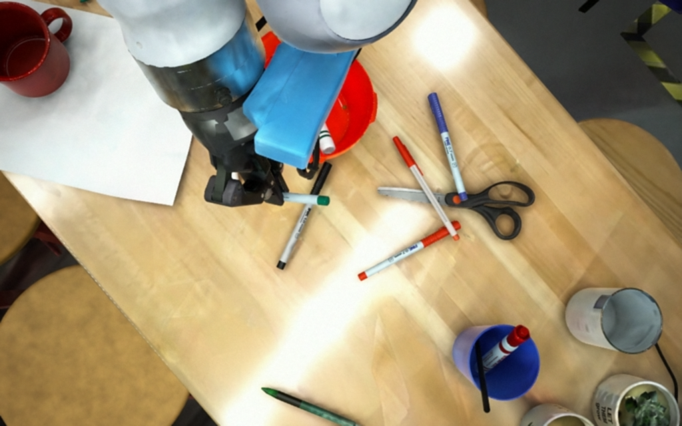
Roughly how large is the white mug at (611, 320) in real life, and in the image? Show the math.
Physical size ~ 10.8 cm
Opposite edges: (566, 320), (662, 320)
Size in pixels = 662 - 566 = 96 px
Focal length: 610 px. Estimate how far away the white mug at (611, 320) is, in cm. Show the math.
Distance = focal length * physical size / size in pixels = 610 * 10.8 / 96 = 68.6 cm
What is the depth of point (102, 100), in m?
0.741
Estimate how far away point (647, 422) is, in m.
0.717
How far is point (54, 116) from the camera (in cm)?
73.3
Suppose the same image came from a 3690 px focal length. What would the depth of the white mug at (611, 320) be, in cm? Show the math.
Distance = focal length * physical size / size in pixels = 3690 * 10.8 / 96 = 415.1 cm
